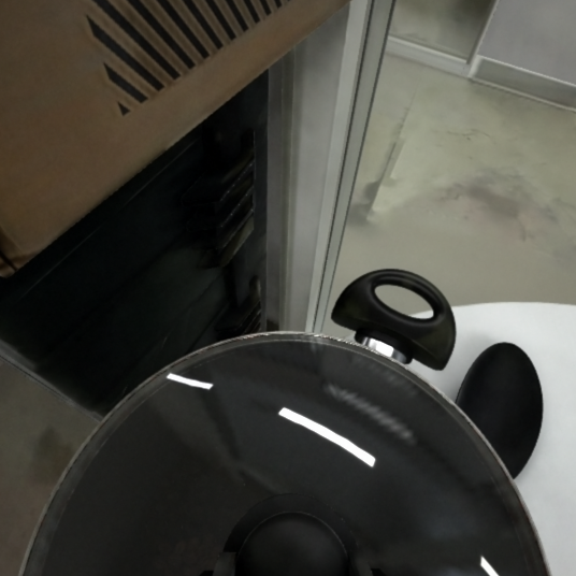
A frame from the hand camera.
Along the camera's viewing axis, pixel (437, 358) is 25 cm out.
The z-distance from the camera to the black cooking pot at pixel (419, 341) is 25 cm.
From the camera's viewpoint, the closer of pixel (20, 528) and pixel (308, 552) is pixel (308, 552).
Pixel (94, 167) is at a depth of 17 cm.
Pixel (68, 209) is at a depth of 16 cm.
